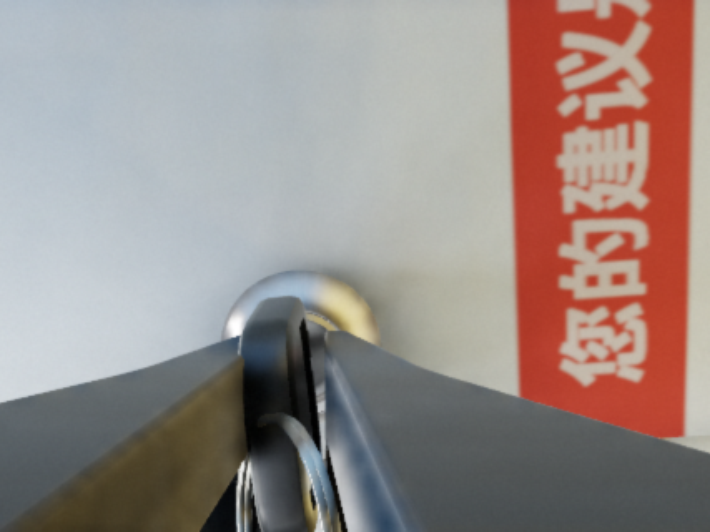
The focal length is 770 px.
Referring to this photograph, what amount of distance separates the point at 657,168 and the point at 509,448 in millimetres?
69

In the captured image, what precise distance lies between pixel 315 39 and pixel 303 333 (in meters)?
0.035

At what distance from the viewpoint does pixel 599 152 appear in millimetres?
93

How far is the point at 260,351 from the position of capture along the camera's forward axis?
0.219 ft

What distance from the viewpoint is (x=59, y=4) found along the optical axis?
0.292ft

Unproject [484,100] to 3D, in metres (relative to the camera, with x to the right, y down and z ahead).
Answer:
(0.015, -0.020, 0.092)

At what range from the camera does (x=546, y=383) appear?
100mm

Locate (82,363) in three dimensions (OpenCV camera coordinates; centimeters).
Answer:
(-3.6, 1.3, 9.9)

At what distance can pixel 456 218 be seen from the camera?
9.5 centimetres

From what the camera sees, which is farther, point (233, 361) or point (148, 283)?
point (148, 283)

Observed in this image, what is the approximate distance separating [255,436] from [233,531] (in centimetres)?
1.5

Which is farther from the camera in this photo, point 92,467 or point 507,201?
point 507,201

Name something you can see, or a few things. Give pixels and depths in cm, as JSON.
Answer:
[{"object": "black key", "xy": [283, 353], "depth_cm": 6.7}]

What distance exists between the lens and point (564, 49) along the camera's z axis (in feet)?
0.296

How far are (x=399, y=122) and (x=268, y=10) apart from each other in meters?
0.020

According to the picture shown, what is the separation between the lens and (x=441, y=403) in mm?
45

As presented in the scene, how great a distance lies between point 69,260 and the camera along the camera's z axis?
0.315 feet

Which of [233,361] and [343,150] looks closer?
[233,361]
